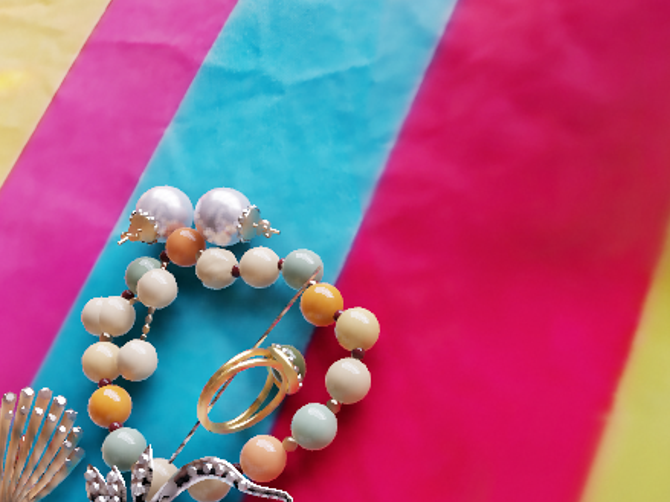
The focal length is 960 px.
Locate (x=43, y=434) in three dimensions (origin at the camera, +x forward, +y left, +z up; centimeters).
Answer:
(22.5, 6.6, -4.2)

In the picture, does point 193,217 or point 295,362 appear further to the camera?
point 193,217

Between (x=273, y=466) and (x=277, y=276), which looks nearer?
(x=273, y=466)

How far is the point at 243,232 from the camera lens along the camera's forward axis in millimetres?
230

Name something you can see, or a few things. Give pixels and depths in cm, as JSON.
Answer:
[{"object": "gold ring", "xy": [278, 362], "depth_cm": 20.7}, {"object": "pearl earring", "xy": [153, 209], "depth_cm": 23.6}, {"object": "multicolour bead bracelet", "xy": [309, 420], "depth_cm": 20.0}]

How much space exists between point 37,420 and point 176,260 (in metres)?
0.05

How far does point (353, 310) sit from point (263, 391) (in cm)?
2.8

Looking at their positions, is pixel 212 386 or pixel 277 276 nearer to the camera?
pixel 212 386

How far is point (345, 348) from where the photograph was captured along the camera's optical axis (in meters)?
0.21

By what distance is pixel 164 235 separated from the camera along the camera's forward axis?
9.40 inches

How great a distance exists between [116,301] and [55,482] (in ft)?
0.14

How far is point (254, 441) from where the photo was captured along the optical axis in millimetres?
203

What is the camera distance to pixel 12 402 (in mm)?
223

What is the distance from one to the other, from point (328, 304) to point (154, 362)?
0.05 m

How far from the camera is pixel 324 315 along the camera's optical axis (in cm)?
21.2

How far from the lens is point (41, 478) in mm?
224

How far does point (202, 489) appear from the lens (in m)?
0.20

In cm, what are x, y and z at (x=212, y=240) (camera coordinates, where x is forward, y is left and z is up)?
(23.2, 2.9, 0.3)
